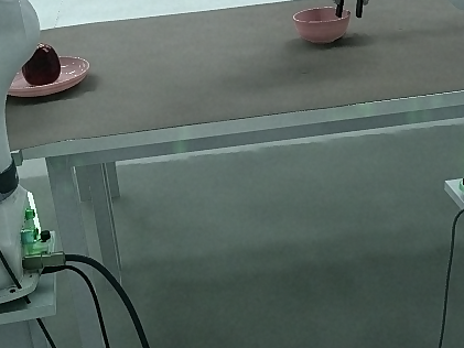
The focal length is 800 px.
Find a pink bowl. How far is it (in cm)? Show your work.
Position in the image: (319, 23)
Opposite edges: (295, 25), (348, 25)
Apparent size = 348 - 295 = 53 px
Real size ≈ 10.8 cm
Distance from the camera = focal length · real size / apparent size = 800 · 10.8 / 53 = 163.0 cm
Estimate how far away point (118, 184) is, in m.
2.82
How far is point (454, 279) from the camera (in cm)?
214.0
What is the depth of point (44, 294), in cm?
111.2
